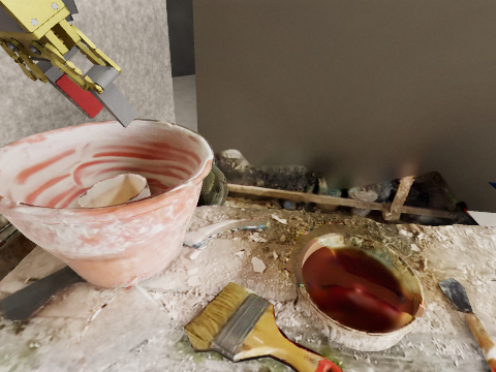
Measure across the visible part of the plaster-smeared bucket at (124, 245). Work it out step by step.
Physical size ≈ 25.8 cm
Opposite edges: (40, 133), (183, 237)
Size in pixels = √((183 − 40)² + (237 − 133)²) = 177 px
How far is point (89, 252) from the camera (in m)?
0.346
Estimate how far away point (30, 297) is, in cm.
40.5
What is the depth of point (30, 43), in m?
0.267
